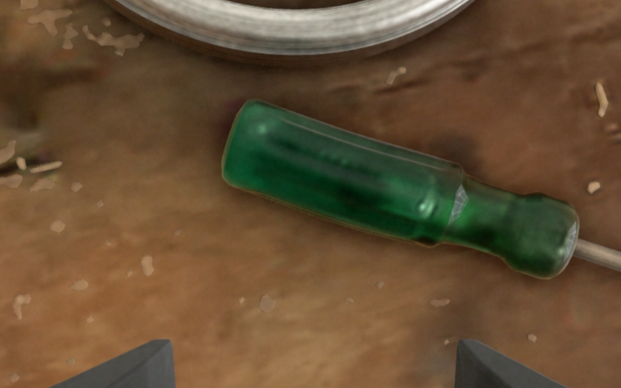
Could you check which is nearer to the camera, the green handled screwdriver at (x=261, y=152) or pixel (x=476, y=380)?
Pixel (x=476, y=380).
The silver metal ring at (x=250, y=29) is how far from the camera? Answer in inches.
8.6 in.
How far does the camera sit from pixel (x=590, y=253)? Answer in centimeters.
22.7 cm.
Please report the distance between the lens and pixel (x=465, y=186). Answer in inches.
8.6 in.
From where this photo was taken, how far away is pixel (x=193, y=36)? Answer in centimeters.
22.3 cm.
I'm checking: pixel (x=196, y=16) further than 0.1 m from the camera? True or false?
True.
